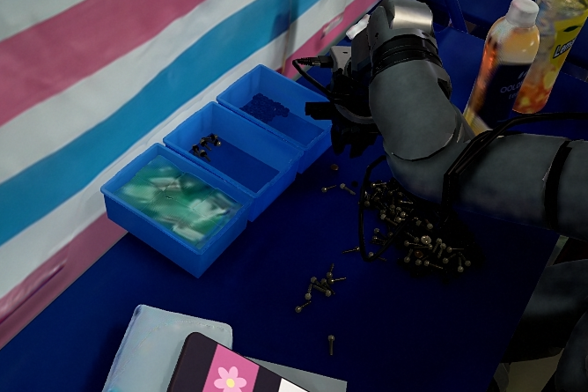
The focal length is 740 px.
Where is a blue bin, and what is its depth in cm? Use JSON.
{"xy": [165, 239], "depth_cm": 75.6}
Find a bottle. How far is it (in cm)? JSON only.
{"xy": [517, 56], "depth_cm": 81.4}
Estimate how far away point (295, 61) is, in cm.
81.5
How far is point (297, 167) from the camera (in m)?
0.86
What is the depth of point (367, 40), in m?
0.70
